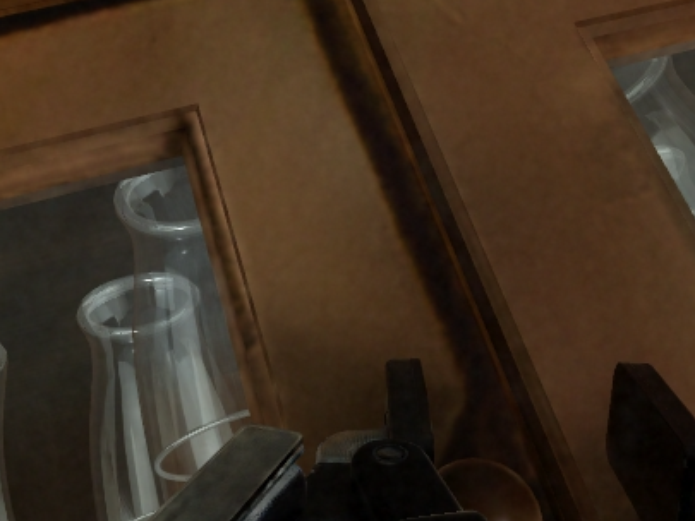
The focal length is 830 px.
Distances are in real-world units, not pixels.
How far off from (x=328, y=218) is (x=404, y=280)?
0.027 m

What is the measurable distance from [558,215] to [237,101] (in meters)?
0.096

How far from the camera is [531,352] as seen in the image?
0.673 feet

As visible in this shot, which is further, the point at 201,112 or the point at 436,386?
the point at 201,112

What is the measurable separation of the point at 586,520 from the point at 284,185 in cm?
11.4

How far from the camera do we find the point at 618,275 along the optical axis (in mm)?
216

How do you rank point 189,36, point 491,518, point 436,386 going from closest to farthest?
point 491,518, point 436,386, point 189,36

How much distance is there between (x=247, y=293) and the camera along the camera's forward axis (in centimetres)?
21.3

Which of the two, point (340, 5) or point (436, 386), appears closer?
point (436, 386)

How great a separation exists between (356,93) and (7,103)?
101mm

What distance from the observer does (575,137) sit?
9.29 inches

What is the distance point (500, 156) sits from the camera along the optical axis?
0.232 meters

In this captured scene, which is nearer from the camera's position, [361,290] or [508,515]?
[508,515]

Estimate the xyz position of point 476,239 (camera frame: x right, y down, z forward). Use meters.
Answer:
(0.034, -0.006, 0.220)

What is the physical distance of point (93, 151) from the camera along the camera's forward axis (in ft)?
0.772

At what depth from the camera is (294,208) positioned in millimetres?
224

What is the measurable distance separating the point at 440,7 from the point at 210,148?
0.086m

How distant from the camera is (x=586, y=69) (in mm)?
248

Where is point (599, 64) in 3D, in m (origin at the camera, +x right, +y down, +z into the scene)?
(0.076, -0.060, 0.252)

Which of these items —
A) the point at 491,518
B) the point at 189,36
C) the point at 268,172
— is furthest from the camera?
the point at 189,36

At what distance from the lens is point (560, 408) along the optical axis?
0.199 metres

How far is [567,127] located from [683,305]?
0.197 ft

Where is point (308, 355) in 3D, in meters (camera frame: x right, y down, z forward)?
(-0.010, 0.024, 0.205)
